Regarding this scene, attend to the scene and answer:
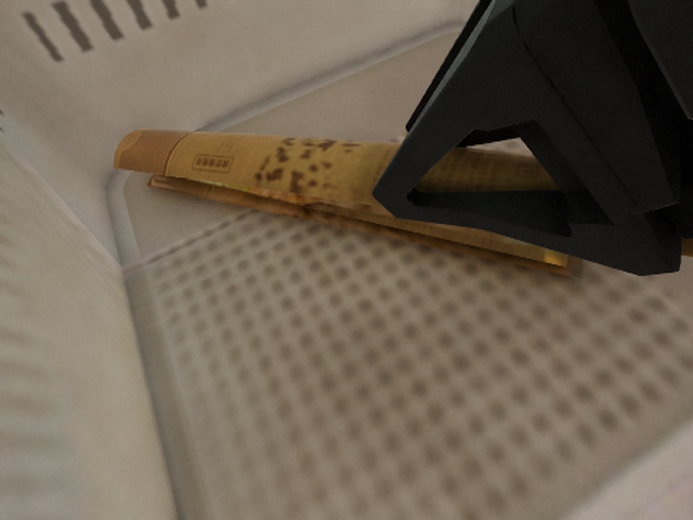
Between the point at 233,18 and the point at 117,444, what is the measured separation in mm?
260

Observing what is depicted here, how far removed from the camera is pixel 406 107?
0.911 ft

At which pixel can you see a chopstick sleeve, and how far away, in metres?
(318, 215), 0.226 metres

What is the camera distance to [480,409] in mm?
166

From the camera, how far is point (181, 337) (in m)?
0.197

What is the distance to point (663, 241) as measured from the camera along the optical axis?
82 mm

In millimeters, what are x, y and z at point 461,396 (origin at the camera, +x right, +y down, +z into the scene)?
(50, 60, 169)

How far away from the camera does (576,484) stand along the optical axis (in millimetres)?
149

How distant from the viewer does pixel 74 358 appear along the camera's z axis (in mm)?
149

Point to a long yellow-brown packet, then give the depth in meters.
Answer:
(189, 152), 0.192 meters

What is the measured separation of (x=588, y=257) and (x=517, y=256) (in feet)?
0.357

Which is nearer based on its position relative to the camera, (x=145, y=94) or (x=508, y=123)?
(x=508, y=123)

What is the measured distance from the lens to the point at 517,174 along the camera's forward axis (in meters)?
0.129

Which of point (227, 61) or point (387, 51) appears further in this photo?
point (387, 51)

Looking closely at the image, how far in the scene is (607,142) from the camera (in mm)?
65

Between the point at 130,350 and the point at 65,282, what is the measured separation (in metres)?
0.044

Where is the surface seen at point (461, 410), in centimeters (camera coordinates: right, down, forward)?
(4.9, 6.5, 16.6)

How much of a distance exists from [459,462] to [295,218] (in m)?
0.153

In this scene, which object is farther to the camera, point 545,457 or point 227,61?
point 227,61
